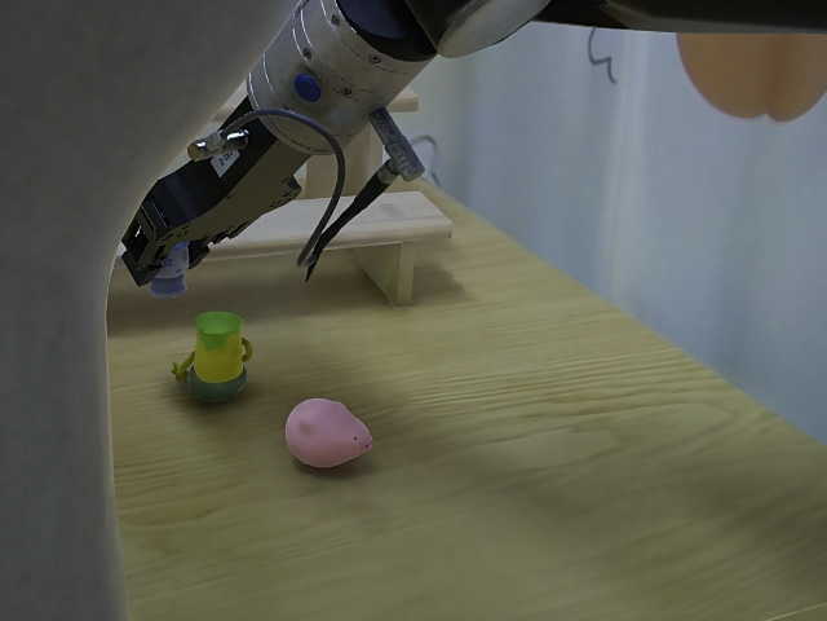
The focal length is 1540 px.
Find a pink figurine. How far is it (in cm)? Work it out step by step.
Pixel: (335, 431)
Edges: (296, 406), (348, 459)
Apparent size = √((348 - 296)² + (459 - 406)²) = 74 px
Physical size ≈ 3.6 cm
Distance = focal length · physical size / apparent size = 1540 · 3.6 / 74 = 74.9 cm
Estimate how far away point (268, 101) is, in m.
0.658
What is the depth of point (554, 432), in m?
0.796
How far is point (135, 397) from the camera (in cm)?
81.2
